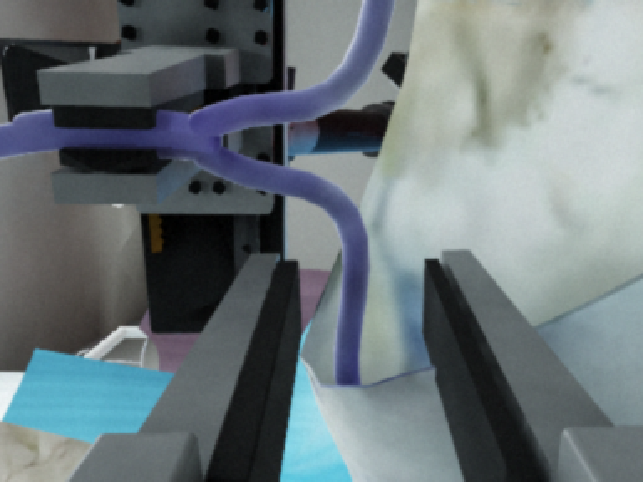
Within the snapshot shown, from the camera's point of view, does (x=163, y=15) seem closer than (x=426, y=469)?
No

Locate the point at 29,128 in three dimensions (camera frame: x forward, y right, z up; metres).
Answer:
(0.073, -0.038, 0.015)

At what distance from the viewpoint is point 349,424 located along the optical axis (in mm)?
79

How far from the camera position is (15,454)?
363 millimetres

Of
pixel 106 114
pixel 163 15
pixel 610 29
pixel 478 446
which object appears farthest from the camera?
pixel 163 15

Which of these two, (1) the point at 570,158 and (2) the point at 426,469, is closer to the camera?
(2) the point at 426,469

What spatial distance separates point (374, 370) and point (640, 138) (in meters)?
0.07

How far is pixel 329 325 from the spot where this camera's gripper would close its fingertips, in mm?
18

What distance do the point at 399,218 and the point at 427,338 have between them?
0.140 ft

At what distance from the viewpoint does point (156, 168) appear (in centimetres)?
7.7

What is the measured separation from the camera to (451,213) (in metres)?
0.12

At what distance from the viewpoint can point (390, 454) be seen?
7.6 cm

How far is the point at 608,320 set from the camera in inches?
2.42

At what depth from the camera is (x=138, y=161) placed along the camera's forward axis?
7.3 cm

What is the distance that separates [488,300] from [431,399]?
0.67 inches

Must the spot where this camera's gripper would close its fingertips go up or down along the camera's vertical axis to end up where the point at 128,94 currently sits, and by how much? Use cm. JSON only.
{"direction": "up", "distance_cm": 2.7}

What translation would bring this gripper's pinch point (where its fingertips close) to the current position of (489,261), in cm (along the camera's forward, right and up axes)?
(2.8, 2.8, 0.4)

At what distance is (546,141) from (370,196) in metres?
0.04

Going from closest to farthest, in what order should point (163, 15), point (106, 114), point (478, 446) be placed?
point (478, 446), point (106, 114), point (163, 15)

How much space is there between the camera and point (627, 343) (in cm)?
6.3

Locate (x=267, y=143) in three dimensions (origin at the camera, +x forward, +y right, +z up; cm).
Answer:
(14.9, -1.5, 2.7)

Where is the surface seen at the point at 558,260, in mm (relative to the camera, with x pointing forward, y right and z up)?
(104, 46, -4)

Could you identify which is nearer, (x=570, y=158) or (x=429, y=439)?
(x=429, y=439)

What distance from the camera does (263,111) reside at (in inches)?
2.91

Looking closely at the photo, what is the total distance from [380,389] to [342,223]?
24 mm

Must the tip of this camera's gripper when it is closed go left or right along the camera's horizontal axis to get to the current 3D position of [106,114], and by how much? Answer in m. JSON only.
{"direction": "left", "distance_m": 0.033}

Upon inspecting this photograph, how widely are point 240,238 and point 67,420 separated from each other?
48.0 centimetres
